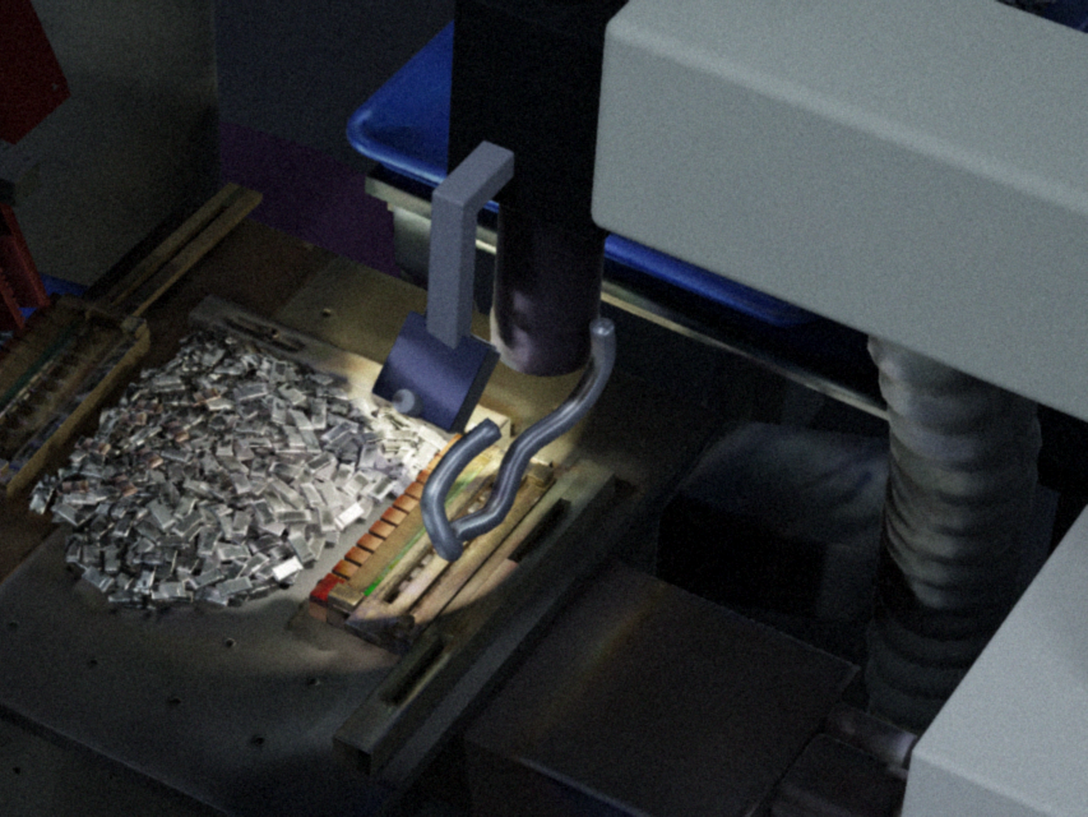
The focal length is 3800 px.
The estimated width of the slotted metal bar at (537,538) is 0.1 ft.
The distance separating the slotted tray at (61,338) and the slotted metal bar at (537,538) is roughly 1.0 ft.
The slotted tray at (61,338) lies at roughly 6.8 ft from the camera.
